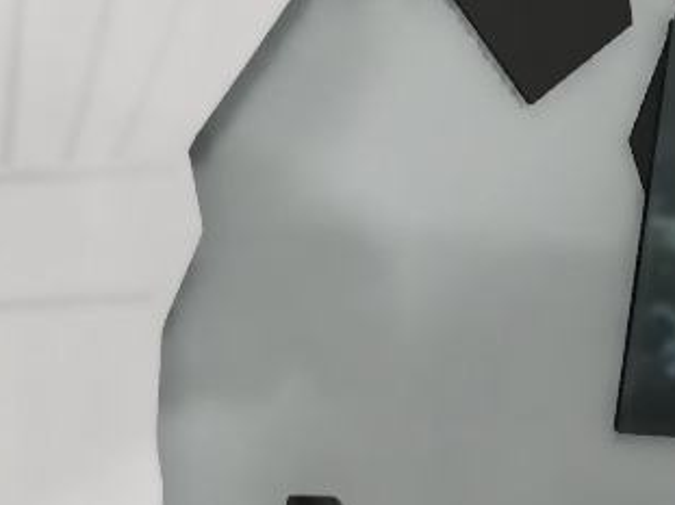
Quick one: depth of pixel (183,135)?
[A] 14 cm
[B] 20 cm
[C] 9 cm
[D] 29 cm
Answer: [B] 20 cm
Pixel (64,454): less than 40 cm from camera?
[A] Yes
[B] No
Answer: [A] Yes
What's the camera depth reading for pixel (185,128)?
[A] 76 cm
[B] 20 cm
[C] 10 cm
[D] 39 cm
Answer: [B] 20 cm
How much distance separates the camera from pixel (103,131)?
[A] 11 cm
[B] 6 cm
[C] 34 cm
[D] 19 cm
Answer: [D] 19 cm
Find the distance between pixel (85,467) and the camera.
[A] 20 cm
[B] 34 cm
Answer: [A] 20 cm
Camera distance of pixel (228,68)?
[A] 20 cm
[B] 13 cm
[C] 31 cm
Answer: [A] 20 cm
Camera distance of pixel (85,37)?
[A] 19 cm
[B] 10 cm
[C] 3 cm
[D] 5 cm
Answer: [A] 19 cm
